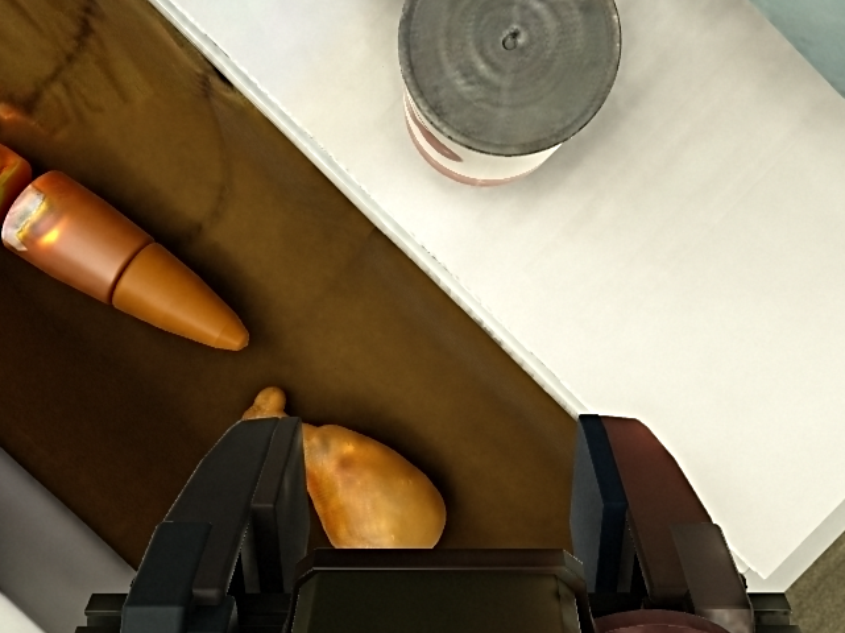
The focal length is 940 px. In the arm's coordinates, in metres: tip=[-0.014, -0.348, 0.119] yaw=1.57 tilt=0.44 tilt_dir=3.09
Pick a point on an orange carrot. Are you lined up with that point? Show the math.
Orange carrot: at (42, 228)
Spot straight below the gripper: (428, 374)
Offset right in the picture ≈ -0.137 m
Offset up in the picture ≈ 0.054 m
Picture right, in the arm's axes = (cos(yaw), sin(yaw)) = (cos(1.57), sin(1.57)) = (0.001, 1.000)
Picture up, in the arm's axes = (-sin(yaw), cos(yaw)) = (-1.000, 0.001)
Move = offset right × picture right + offset up × picture up = -0.137 × (0.001, 1.000) + 0.054 × (-1.000, 0.001) = (-0.054, -0.137) m
Target = tip + move = (-0.014, -0.348) + (-0.054, -0.137) = (-0.068, -0.485) m
Length of the move = √((-0.054)² + (-0.137)²) = 0.147 m
Lined up (within 0.02 m)? 0.147 ≥ 0.02, so no
